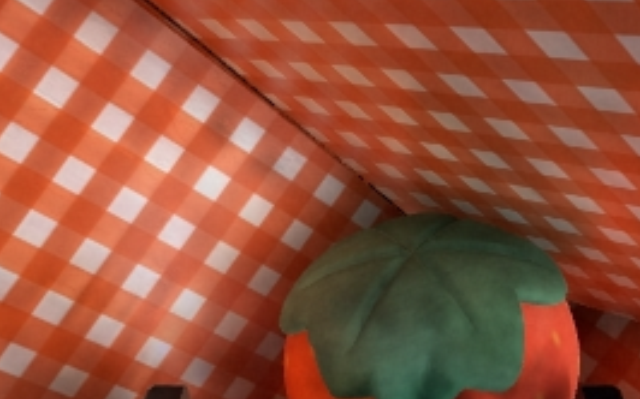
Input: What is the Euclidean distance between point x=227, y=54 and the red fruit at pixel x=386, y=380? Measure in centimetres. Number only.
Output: 5.6
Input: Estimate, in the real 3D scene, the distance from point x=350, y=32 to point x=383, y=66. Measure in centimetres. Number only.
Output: 0.8
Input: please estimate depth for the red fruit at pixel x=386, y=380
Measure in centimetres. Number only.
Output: 14.9
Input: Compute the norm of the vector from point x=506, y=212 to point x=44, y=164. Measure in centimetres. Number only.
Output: 7.4
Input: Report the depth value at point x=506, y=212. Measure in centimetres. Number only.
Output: 15.9
